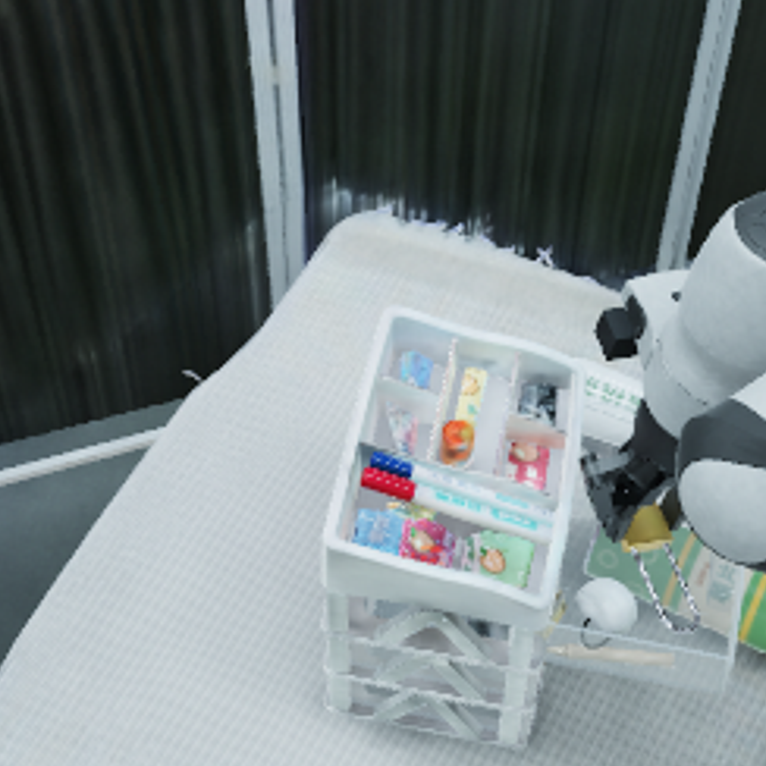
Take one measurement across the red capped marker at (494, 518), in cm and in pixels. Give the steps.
Real size ≈ 10.1 cm
Edges: (415, 492), (552, 538)
Size in pixels = √((552 - 415)² + (538 - 492)²) = 145 px
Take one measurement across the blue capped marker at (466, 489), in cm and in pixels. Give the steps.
Real size ≈ 10.7 cm
Edges: (411, 471), (555, 519)
Size in pixels = √((555 - 411)² + (519 - 471)²) = 152 px
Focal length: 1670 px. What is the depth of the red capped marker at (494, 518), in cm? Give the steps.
Distance from the camera = focal length · real size / size in pixels = 1670 · 10.1 / 145 = 116.3 cm
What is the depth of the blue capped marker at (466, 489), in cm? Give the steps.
Distance from the camera = focal length · real size / size in pixels = 1670 · 10.7 / 152 = 117.6 cm
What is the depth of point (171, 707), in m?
1.299
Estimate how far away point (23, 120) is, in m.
1.771
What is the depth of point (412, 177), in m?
2.052
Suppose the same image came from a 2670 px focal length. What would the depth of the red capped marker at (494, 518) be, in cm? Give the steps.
Distance from the camera = focal length · real size / size in pixels = 2670 · 10.1 / 145 = 186.0 cm
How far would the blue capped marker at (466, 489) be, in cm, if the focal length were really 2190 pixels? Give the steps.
Distance from the camera = focal length · real size / size in pixels = 2190 · 10.7 / 152 = 154.2 cm
